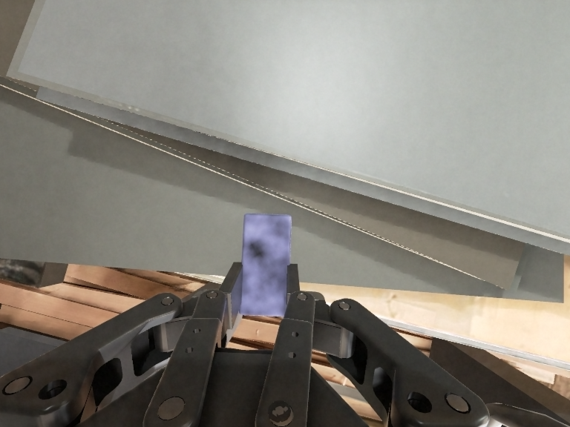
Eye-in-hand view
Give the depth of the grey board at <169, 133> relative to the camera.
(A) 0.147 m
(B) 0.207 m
B

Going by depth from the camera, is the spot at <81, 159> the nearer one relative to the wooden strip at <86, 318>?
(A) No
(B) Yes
B

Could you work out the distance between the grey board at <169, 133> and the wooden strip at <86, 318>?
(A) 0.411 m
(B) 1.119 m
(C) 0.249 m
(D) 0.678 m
B

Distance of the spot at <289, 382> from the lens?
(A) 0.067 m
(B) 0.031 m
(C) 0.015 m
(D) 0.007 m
A

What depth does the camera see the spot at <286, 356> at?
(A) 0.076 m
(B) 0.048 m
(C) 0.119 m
A

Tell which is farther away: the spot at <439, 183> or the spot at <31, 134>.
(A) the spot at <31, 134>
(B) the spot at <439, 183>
A

